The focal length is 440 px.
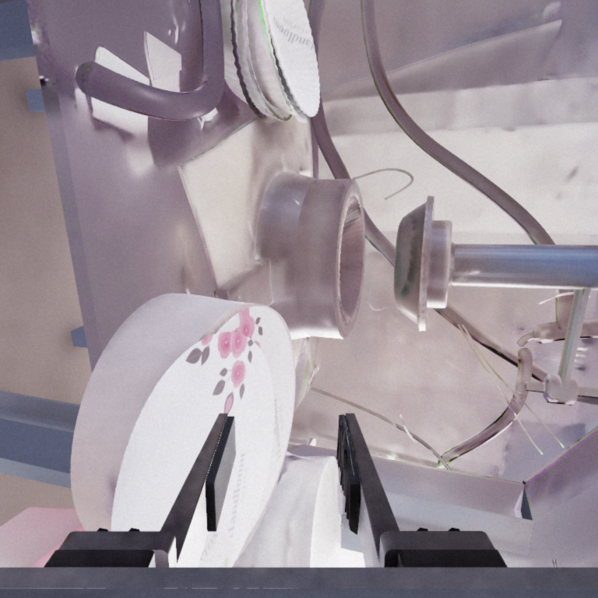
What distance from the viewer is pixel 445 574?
9.3cm

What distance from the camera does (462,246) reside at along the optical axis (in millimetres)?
509

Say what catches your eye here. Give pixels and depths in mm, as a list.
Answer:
- white paper offcuts (164, 61): 360 mm
- press ram (444, 268): 479 mm
- hose (179, 110): 301 mm

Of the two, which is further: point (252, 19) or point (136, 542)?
point (252, 19)

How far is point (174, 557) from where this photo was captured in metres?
0.108

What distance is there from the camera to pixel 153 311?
34.0cm

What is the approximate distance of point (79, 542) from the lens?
0.106 m

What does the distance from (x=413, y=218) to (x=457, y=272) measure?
3.16 inches

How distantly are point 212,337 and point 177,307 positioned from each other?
0.059 meters

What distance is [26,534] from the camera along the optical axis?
2.413ft

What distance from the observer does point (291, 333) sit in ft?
1.792

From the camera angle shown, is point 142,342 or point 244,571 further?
point 142,342

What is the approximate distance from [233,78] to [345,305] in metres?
0.309

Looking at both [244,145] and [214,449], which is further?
[244,145]

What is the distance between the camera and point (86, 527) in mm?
307

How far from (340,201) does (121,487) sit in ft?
1.173

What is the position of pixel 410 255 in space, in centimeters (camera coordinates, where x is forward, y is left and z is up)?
(47.5, -12.0, 4.7)

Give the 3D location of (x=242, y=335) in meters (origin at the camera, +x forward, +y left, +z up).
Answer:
(0.334, 0.043, -0.027)
